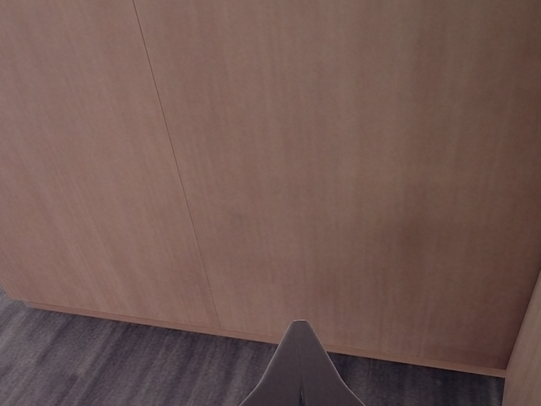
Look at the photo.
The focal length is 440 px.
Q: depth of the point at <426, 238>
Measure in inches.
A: 21.1in
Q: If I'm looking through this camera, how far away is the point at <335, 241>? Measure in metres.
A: 0.576m
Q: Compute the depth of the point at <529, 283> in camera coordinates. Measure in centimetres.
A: 53.3cm
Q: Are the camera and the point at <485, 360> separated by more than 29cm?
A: yes
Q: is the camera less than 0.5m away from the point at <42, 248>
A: no
